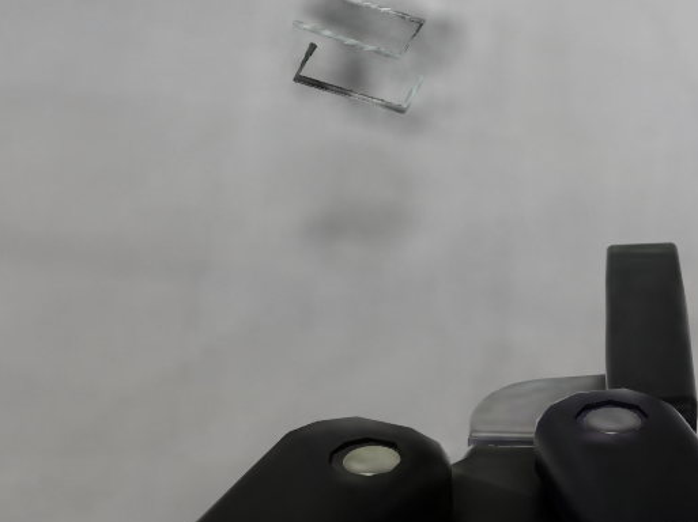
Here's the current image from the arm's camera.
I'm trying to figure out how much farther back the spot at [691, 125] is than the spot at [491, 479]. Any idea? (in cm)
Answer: 12.0
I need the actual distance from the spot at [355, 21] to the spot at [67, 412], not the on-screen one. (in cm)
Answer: 6.1
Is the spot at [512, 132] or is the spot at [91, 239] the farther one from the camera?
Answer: spot at [512, 132]
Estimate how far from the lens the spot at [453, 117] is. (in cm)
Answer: 21.8
